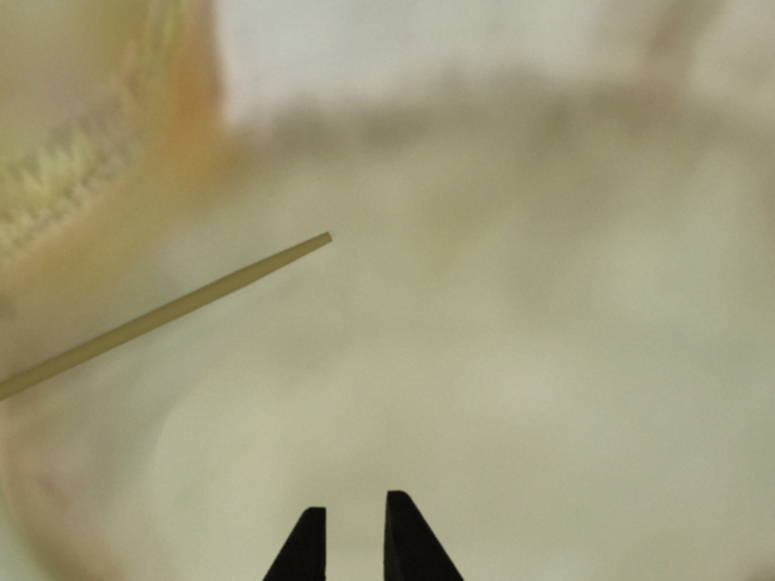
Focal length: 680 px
**Which horizontal and vertical shift centers the end effector on the skewer located at (10,383)?**
left: 72 millimetres, up: 3 millimetres

**how far to the spot at pixel (221,12) from the fingertips**
85 millimetres

**Which direction, up or down in its own view, must the hand go to point right at the spot at pixel (447,93)?**
up

**I'd like to know the vertical offset, gripper frame, from my fingers' line to the spot at pixel (560,77).**
up: 63 millimetres

